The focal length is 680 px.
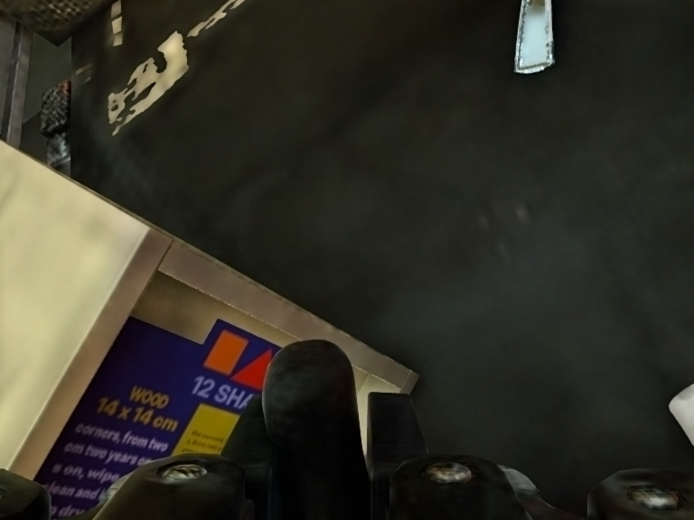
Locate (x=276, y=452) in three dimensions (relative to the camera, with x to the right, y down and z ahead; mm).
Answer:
(-9, 24, 85)

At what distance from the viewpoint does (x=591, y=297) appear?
0.238m

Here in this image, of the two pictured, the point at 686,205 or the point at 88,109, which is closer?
the point at 686,205

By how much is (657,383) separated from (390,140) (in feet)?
0.527

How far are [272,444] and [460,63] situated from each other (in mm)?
262

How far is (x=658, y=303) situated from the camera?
225 millimetres

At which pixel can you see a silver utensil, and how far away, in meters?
[539, 51], 0.287 meters

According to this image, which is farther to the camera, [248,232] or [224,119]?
[224,119]

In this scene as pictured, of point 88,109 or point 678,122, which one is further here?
point 88,109

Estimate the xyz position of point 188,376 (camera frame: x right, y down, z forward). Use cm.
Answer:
(-4.7, 3.5, 20.1)

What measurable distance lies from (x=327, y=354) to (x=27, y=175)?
0.148m

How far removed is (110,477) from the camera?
19.3cm

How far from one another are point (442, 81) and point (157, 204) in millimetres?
186

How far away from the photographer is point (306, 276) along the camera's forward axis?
1.036ft

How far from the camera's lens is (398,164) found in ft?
1.020

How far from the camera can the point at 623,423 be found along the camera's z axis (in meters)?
0.217

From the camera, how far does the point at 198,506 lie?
6.0 centimetres

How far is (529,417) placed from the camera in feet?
0.770
